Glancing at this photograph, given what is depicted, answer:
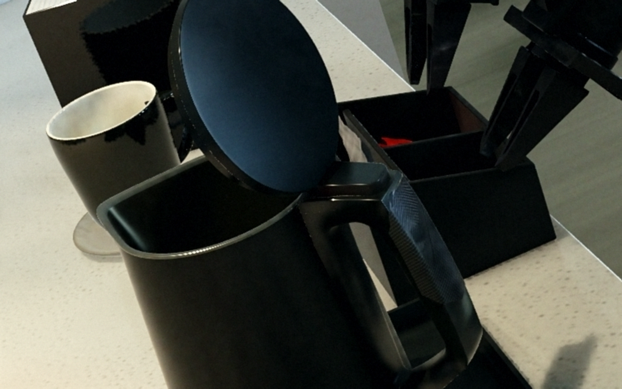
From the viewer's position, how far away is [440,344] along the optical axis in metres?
1.037

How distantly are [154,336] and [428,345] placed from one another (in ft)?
0.675

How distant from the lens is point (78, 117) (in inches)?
52.15

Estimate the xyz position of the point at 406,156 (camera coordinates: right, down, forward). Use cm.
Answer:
(6.4, -2.5, 114.3)

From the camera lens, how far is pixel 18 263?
1340mm

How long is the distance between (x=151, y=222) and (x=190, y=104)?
6.24 inches

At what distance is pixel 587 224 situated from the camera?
280.9 cm

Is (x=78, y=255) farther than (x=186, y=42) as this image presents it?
Yes

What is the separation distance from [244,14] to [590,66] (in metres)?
0.254

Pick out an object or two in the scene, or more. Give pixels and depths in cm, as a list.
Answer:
- black pitcher (253,225): 97.5 cm

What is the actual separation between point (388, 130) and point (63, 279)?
27.4 cm

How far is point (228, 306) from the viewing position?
864mm

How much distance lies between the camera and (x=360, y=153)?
1168mm

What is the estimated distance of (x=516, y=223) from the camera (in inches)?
43.15

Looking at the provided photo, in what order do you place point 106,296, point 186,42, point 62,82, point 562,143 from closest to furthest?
point 186,42
point 106,296
point 62,82
point 562,143

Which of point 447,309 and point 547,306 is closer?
point 447,309

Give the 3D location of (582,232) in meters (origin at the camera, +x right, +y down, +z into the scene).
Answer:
(0.443, 0.063, 2.791)

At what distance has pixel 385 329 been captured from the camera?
91.4 centimetres
